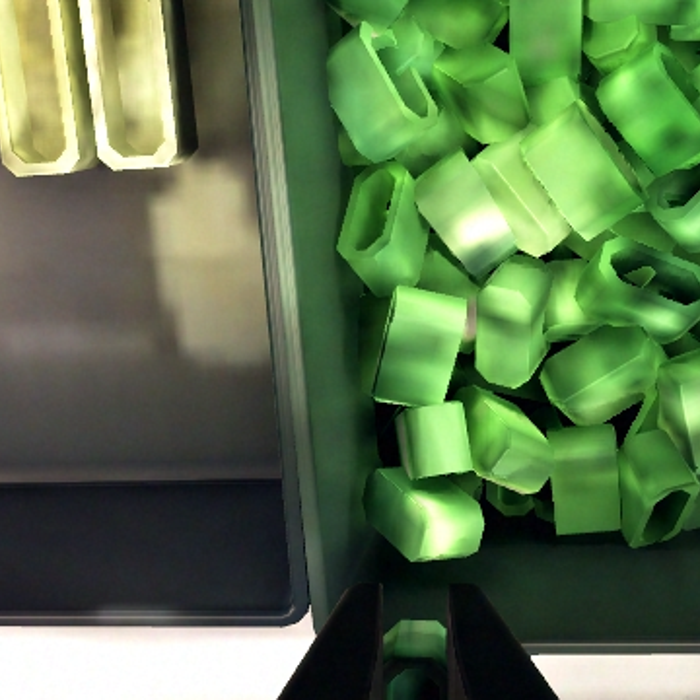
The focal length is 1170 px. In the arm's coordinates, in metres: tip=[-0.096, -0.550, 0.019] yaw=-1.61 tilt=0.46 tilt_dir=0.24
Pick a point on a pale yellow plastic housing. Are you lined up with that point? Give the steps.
Pale yellow plastic housing: pixel (125, 43)
Where the gripper would land: (445, 557)
Error right in the image ≈ -0.046 m
Error up in the image ≈ 0.068 m
Image right, in the arm's axes = (cos(yaw), sin(yaw)) = (cos(-1.61), sin(-1.61)) = (-0.039, -0.999)
Image up, in the arm's axes = (-sin(yaw), cos(yaw)) = (0.999, -0.039)
Move = error right × image right + error up × image up = -0.046 × (-0.039, -0.999) + 0.068 × (0.999, -0.039) = (0.070, 0.043) m
Goal = tip + move = (-0.096, -0.550) + (0.070, 0.043) = (-0.026, -0.507) m
Distance to move = √(0.070² + 0.043²) = 0.082 m
Lined up (within 0.02 m)? 0.082 ≥ 0.02, so no
